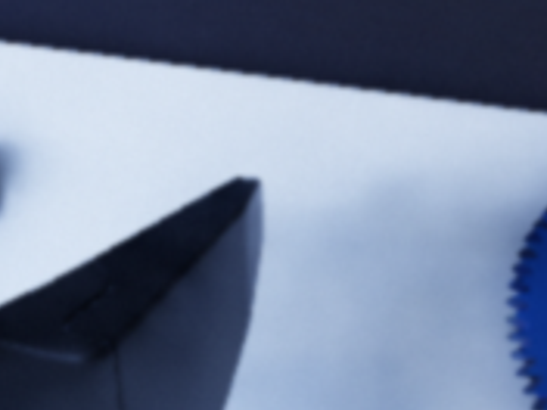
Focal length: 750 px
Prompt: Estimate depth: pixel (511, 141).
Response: About 15.1 cm.

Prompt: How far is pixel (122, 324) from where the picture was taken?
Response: About 6.7 cm.

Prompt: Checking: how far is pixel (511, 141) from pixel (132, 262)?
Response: About 9.8 cm.

